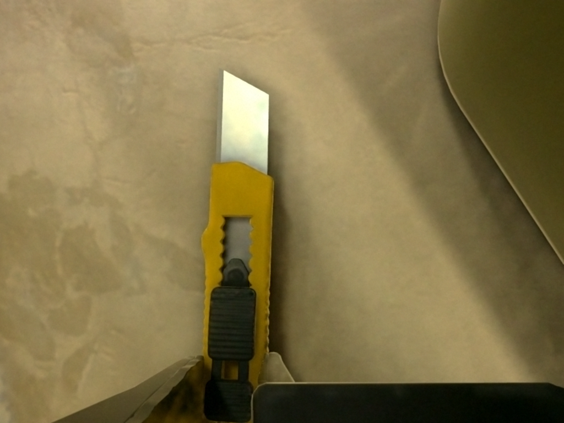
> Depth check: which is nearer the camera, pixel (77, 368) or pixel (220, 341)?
Pixel (220, 341) is the nearer one.
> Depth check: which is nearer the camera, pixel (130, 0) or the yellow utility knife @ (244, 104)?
The yellow utility knife @ (244, 104) is the nearer one.
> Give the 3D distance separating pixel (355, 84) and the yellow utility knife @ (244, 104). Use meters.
~0.048 m
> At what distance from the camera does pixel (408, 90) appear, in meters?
Around 0.163 m.
